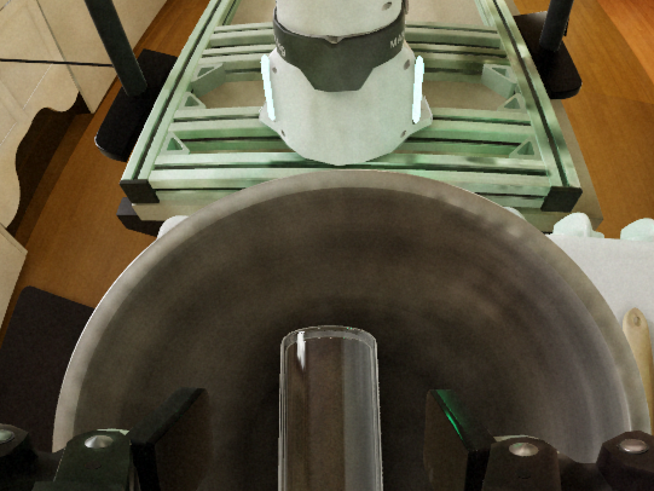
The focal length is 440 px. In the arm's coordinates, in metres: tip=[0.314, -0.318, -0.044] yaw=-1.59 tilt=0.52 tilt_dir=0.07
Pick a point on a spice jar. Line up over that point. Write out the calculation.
Spice jar: pixel (319, 380)
Spot straight below the gripper: (328, 438)
Offset right in the picture ≈ -0.003 m
Offset up in the picture ≈ 0.021 m
Picture right, in the arm's axes = (cos(yaw), sin(yaw)) = (cos(-1.59), sin(-1.59)) = (-0.019, -1.000)
Picture up, in the arm's axes = (-sin(yaw), cos(yaw)) = (1.000, -0.019)
Move = offset right × picture right + offset up × picture up = -0.003 × (-0.019, -1.000) + 0.021 × (1.000, -0.019) = (0.021, 0.003) m
Target = tip + move = (0.314, -0.318) + (0.021, 0.003) = (0.335, -0.315) m
Length of the move = √(0.021² + 0.003²) = 0.021 m
Lined up before the move (within 0.02 m)? 0.021 ≥ 0.02, so no
